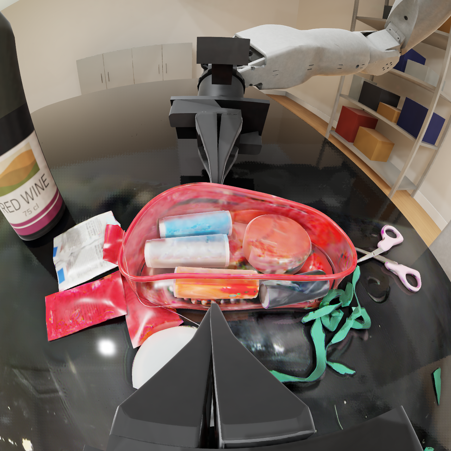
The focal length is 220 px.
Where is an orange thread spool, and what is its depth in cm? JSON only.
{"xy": [186, 285], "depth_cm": 12.2}
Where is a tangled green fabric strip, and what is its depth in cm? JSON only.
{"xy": [330, 318], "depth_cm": 13.9}
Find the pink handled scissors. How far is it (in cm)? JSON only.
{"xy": [395, 269], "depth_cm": 16.4}
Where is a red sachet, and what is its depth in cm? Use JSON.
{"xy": [69, 304], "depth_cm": 12.6}
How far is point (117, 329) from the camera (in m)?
0.13
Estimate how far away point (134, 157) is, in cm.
27.8
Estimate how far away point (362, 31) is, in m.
0.29
